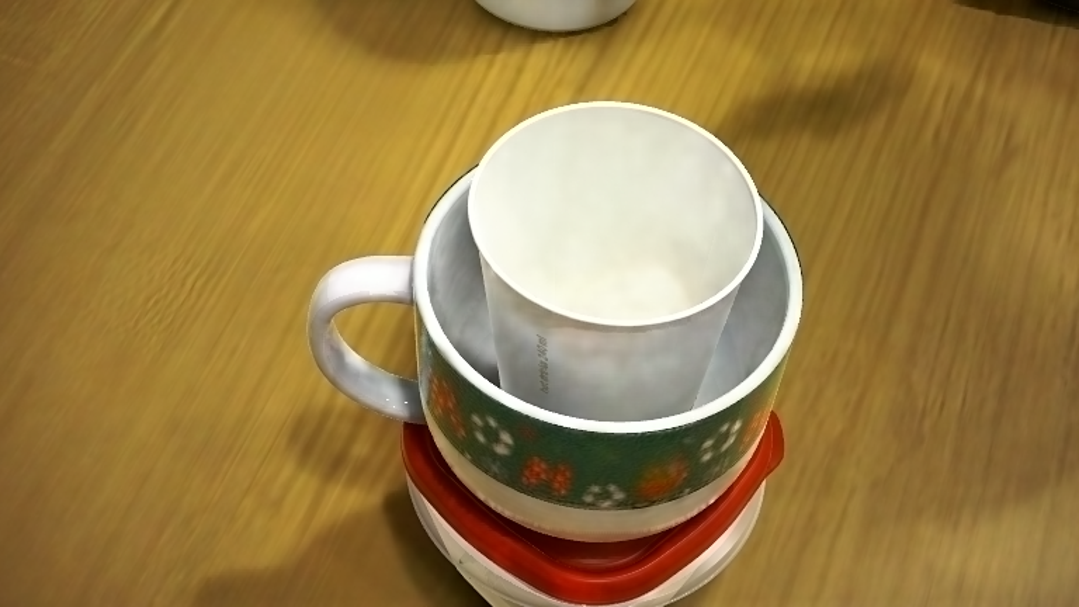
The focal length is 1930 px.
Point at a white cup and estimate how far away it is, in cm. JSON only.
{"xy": [590, 229], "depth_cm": 63.6}
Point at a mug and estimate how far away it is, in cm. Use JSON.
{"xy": [604, 471], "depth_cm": 57.5}
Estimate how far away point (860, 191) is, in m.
0.846
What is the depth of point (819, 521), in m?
0.738
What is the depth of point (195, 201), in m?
0.823
